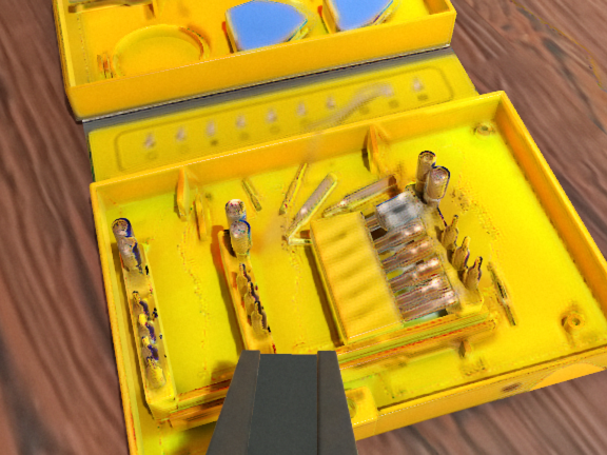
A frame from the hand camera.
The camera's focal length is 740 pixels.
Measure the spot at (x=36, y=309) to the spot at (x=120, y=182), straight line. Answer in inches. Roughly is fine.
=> I'd say 2 in.
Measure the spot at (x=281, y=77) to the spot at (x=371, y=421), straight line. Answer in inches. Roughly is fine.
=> I'd say 6 in.
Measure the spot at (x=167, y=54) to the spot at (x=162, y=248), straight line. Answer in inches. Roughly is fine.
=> I'd say 4 in.
